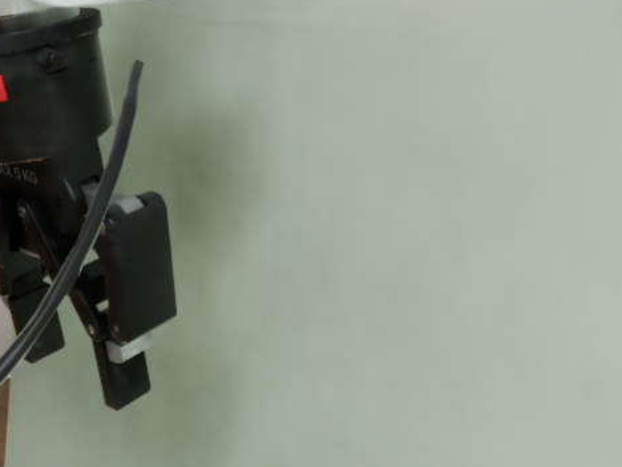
**From the camera, how far is the spot at pixel (49,398) (inches)?**
Depth: 26.8 inches.

**Which has the larger distance to the camera, the spot at pixel (303,11) or the spot at pixel (491,329)?**
The spot at pixel (303,11) is farther.

**In this picture, how far from the camera is the spot at pixel (201,362) (inches)?**
It's roughly 20.0 inches from the lens.

**From the camera, how far is the spot at pixel (584,422) (inches)?**
Depth: 12.3 inches.

